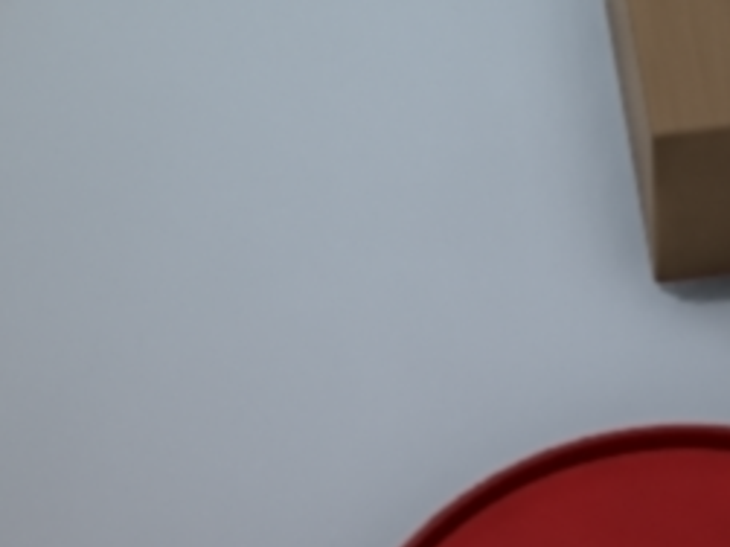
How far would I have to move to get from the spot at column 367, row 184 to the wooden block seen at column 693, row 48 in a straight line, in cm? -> It's about 5.0 cm.
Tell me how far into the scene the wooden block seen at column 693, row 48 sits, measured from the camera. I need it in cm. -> 23.8 cm, roughly.
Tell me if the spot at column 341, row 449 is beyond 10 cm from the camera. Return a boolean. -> True
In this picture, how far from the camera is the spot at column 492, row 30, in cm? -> The camera is 28.2 cm from the spot at column 492, row 30.
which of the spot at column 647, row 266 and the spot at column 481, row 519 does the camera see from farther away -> I think the spot at column 647, row 266.
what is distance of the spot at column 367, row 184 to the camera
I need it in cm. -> 27.0 cm from the camera.
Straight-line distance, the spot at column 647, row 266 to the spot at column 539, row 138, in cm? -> The distance is about 2.3 cm.
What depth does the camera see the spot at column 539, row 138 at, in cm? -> The spot at column 539, row 138 sits about 27.1 cm away.
